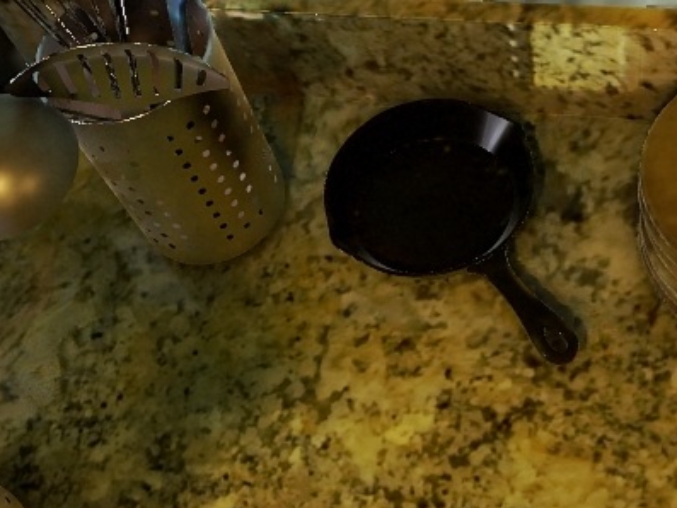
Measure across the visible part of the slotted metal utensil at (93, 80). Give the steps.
Physical span ≈ 11.7 cm
Opposite edges: (10, 80), (231, 80)
Span in the image = 231 − 10 = 221 px
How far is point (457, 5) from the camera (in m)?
0.74
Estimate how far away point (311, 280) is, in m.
0.78
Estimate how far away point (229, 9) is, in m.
0.78
